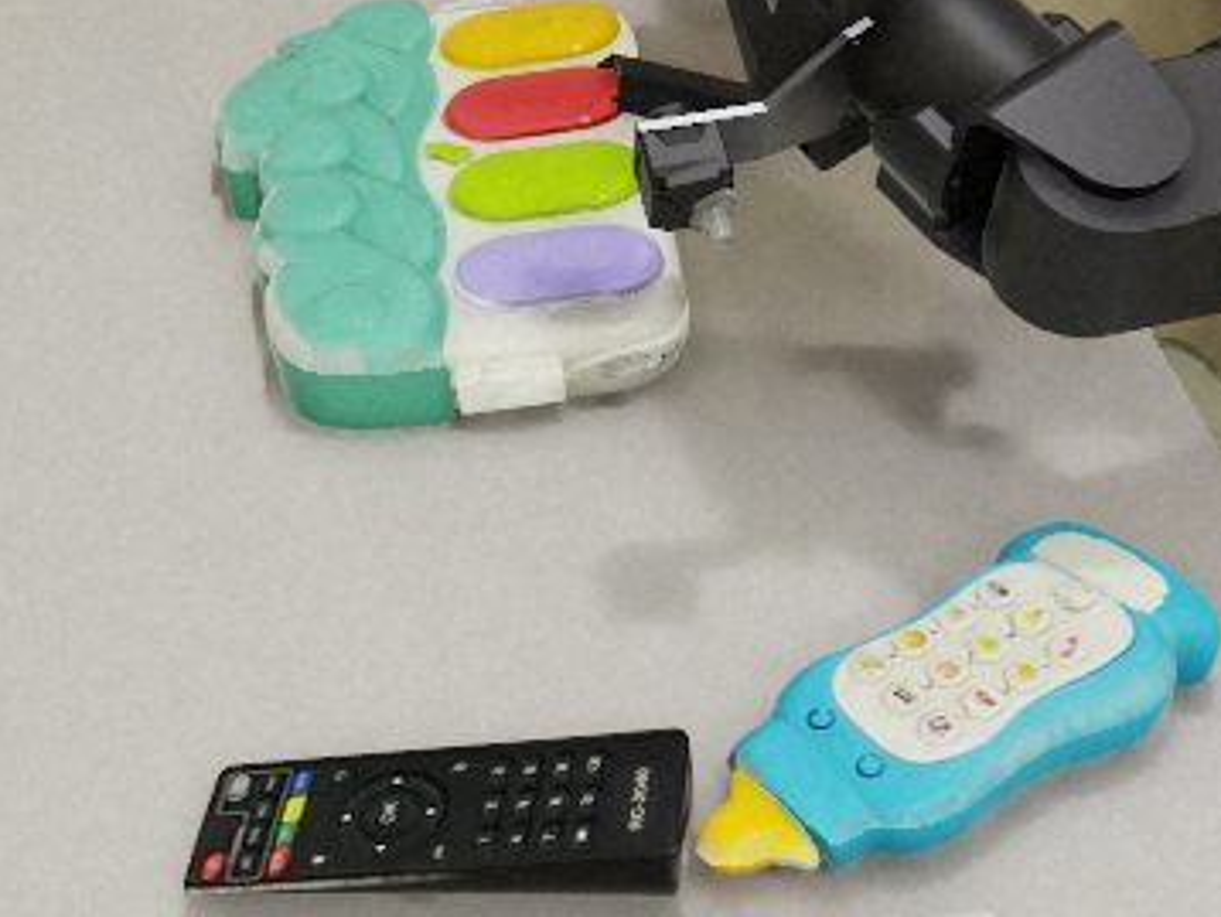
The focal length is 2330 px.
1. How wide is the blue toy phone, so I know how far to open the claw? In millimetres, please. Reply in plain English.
The blue toy phone has a width of 61 millimeters.
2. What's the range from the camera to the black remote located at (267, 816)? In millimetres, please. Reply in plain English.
In this image, the depth of the black remote located at (267, 816) is roughly 674 millimeters.
